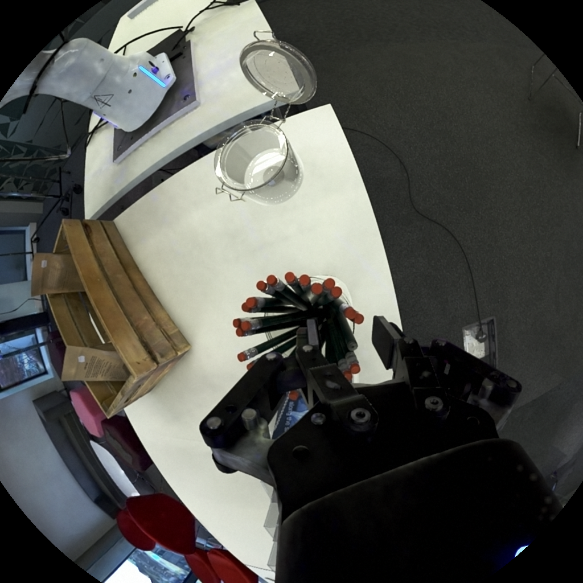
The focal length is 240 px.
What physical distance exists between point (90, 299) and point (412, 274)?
1.086 meters

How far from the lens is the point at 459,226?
0.864 metres

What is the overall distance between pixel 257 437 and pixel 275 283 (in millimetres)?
107

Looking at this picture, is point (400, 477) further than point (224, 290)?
No

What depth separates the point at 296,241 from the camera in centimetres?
33.4

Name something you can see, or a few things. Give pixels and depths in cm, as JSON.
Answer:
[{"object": "pencils", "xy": [276, 341], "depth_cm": 20.5}, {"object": "wooden crate", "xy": [113, 300], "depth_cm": 32.6}, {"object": "clear glass jar", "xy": [267, 164], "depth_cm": 32.2}, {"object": "pencil", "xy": [348, 330], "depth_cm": 17.7}]

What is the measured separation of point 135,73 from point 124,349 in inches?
18.89

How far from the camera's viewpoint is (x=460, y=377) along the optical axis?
0.090 m

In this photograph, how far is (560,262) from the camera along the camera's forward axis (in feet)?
2.267

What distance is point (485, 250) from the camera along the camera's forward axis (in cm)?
84.0

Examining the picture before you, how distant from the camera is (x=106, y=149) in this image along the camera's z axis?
1.321ft

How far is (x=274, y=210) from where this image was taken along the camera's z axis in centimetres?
33.6

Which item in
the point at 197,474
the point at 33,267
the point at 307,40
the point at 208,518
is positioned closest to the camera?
the point at 33,267

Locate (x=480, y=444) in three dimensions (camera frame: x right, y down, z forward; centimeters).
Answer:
(3.7, 3.0, 3.0)

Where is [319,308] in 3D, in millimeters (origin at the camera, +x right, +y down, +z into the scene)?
(31, 19, 267)

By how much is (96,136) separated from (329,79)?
1.120 metres

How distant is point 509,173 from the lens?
0.733 m

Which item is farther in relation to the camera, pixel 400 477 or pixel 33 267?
pixel 33 267
